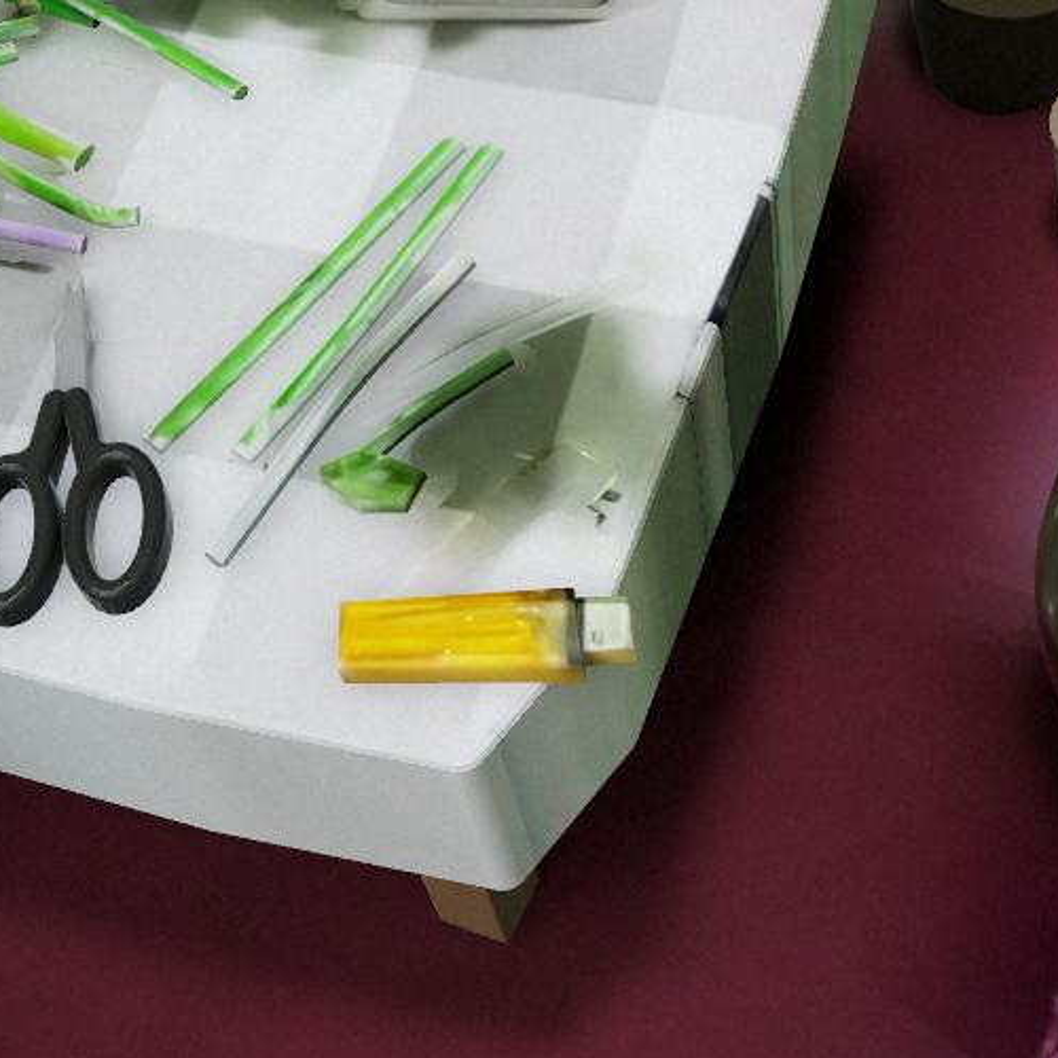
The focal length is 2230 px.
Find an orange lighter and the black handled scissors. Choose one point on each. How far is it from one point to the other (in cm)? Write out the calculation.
Orange lighter: at (527, 644), depth ≈ 61.5 cm
Black handled scissors: at (64, 527), depth ≈ 63.8 cm
Gap in the image plane ≈ 13.9 cm
Depth gap = 63.8 - 61.5 = 2.3 cm
Distance = √(gap in the image plane² + depth gap²) = √(13.9² + 2.3²) = 14.1 cm
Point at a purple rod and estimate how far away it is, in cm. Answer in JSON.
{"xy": [49, 235], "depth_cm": 69.3}
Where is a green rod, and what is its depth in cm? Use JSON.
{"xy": [15, 170], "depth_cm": 70.8}
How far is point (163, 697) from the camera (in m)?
0.622
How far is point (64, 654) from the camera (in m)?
0.630
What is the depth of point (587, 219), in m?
0.701
